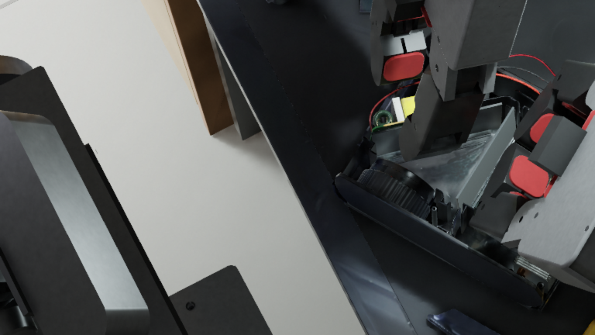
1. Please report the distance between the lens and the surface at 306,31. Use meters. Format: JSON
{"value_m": 2.01}
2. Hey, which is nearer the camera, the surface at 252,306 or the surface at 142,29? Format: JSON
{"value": "surface at 252,306"}
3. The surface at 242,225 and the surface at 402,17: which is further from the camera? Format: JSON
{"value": "surface at 242,225"}
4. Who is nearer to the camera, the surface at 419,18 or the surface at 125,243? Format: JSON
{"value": "surface at 125,243"}
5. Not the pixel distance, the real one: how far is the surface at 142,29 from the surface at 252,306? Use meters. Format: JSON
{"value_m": 0.65}
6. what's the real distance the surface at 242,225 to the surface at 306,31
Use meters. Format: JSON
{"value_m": 0.75}
